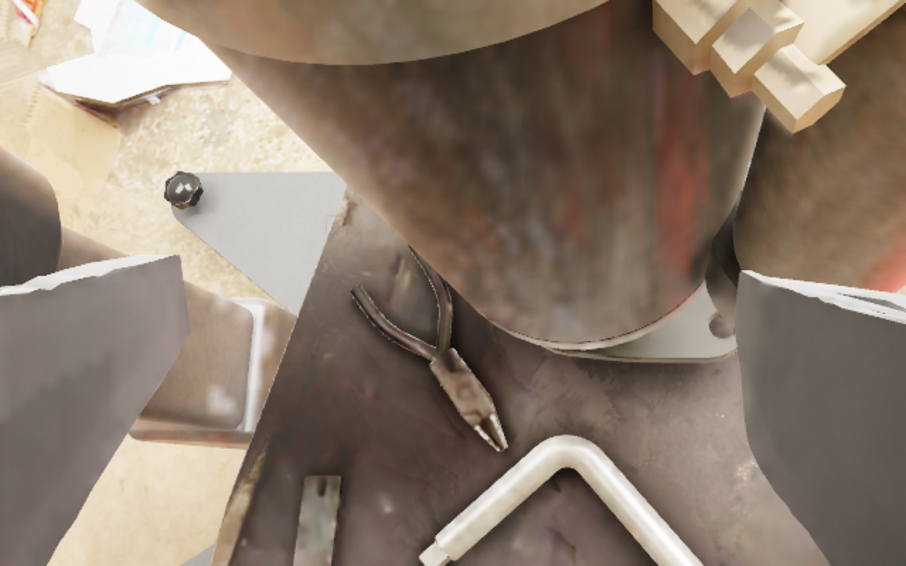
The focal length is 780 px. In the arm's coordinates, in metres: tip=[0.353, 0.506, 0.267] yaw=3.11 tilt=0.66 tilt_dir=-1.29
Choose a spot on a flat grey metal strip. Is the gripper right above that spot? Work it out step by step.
Flat grey metal strip: at (322, 512)
Going straight down, the gripper lands at: (607, 461)
Offset right in the picture ≈ -0.164 m
Offset up in the picture ≈ -0.028 m
Picture right, in the arm's axes = (cos(yaw), sin(yaw)) = (cos(3.11), sin(3.11)) = (-1.000, 0.032)
Picture up, in the arm's axes = (-sin(yaw), cos(yaw)) = (-0.032, -1.000)
Move = offset right · picture right + offset up · picture up = -0.164 · (-1.000, 0.032) + (-0.028) · (-0.032, -1.000) = (0.165, 0.023) m
New position = tip + move = (0.353, 0.506) + (0.165, 0.023) = (0.518, 0.529) m
Distance to move = √(0.165² + 0.023²) = 0.167 m
Lined up (within 0.02 m)? 0.167 ≥ 0.02, so no
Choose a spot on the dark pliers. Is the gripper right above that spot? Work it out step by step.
Dark pliers: at (470, 408)
Going straight down, the gripper lands at: (607, 461)
Offset right in the picture ≈ -0.075 m
Offset up in the picture ≈ 0.030 m
Picture right, in the arm's axes = (cos(yaw), sin(yaw)) = (cos(3.11), sin(3.11)) = (-1.000, 0.032)
Picture up, in the arm's axes = (-sin(yaw), cos(yaw)) = (-0.032, -1.000)
Move = offset right · picture right + offset up · picture up = -0.075 · (-1.000, 0.032) + 0.030 · (-0.032, -1.000) = (0.074, -0.032) m
New position = tip + move = (0.353, 0.506) + (0.074, -0.032) = (0.427, 0.474) m
Distance to move = √(0.074² + (-0.032)²) = 0.081 m
Lined up (within 0.02 m)? 0.081 ≥ 0.02, so no
